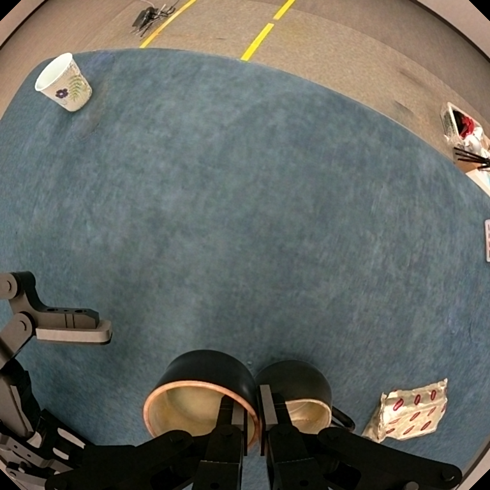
**Question:** How much should the hand move in the plane at right angles to the fingers to point right at the white paper cup @ [64, 81]?
A) left: 25.2 cm / up: 31.5 cm
B) right: 25.2 cm / down: 31.5 cm
C) left: 25.2 cm / down: 31.5 cm
D) right: 25.2 cm / up: 31.5 cm
**Answer:** A

**Question:** Determine if the end effector, advanced 5 cm along its pointing direction, would still be short of the white paper cup @ [64, 81].
A) Yes
B) No
**Answer:** A

